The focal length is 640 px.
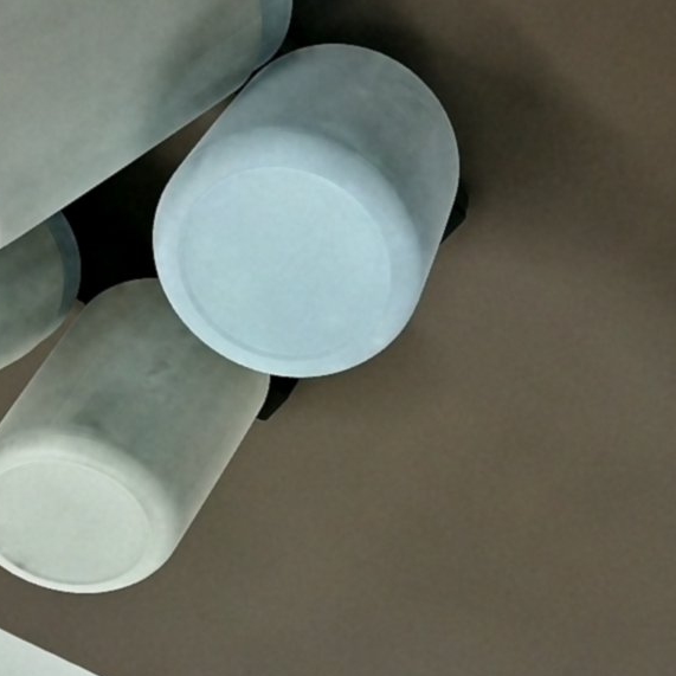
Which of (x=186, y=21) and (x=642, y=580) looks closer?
(x=186, y=21)

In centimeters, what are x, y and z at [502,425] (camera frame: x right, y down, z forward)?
(7.8, 4.0, 29.3)

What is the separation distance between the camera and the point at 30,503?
0.190 m

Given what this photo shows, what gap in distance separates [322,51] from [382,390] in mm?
159

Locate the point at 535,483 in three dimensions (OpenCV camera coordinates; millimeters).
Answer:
(98, 71, 309)

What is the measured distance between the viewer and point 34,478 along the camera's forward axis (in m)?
0.186

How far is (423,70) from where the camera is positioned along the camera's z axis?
0.216 meters

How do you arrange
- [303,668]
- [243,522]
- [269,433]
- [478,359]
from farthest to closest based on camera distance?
[303,668], [243,522], [269,433], [478,359]

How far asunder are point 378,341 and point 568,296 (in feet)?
0.465

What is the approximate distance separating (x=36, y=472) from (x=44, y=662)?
338 mm

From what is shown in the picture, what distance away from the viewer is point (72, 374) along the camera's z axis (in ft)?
0.659

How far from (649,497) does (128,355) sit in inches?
9.69

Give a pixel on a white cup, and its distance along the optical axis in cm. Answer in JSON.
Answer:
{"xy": [123, 474], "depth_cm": 18.2}

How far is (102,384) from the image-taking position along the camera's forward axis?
0.644ft

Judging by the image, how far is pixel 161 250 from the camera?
13.8cm

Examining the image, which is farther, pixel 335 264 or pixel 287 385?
pixel 287 385

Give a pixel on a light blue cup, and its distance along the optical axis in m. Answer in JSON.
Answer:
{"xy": [314, 187], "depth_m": 0.125}

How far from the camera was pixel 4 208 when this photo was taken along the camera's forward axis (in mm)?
131

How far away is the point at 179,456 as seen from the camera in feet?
0.639
